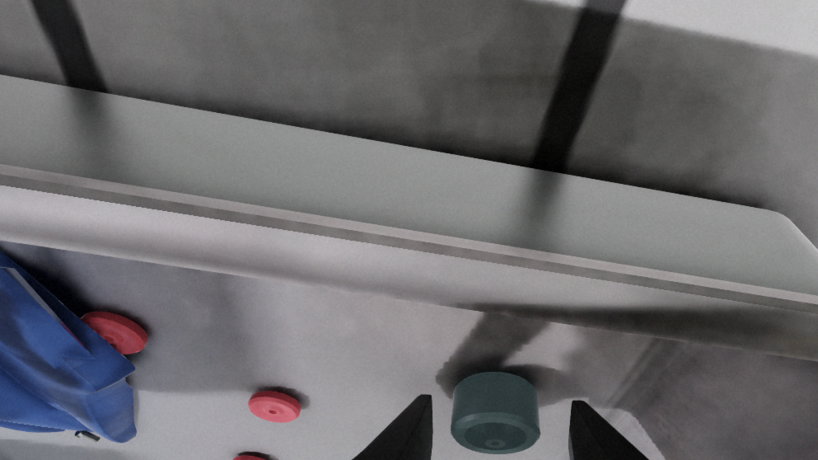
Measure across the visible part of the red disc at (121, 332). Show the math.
True size ≈ 1.3 cm
Edge pixels: (97, 311), (141, 349)
Size in pixels = sqrt((141 - 97)^2 + (349 - 311)^2) = 58 px
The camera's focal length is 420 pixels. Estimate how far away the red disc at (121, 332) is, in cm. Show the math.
Distance = focal length * true size / size in pixels = 420 * 1.3 / 58 = 9.4 cm
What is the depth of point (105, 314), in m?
0.092
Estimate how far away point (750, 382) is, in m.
0.079
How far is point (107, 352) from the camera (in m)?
0.095
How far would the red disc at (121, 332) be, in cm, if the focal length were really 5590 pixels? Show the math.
Distance = focal length * true size / size in pixels = 5590 * 1.3 / 58 = 125.3 cm
